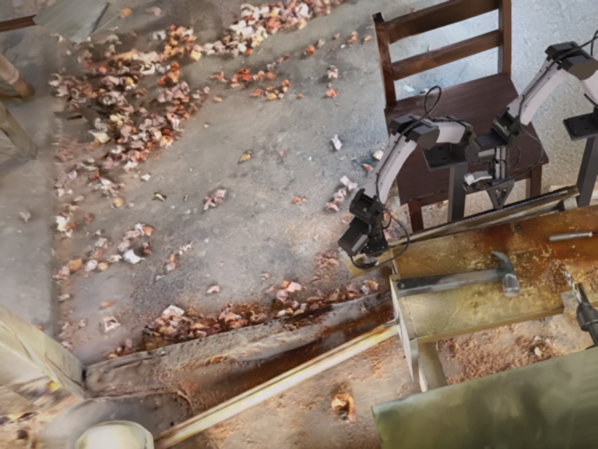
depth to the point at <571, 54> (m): 2.37
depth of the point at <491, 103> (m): 3.20
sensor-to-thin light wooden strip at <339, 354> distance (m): 3.22
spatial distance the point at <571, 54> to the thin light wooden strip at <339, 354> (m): 1.38
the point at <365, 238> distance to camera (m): 2.37
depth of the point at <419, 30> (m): 3.06
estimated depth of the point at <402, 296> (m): 2.42
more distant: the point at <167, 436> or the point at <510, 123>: point at <167, 436>
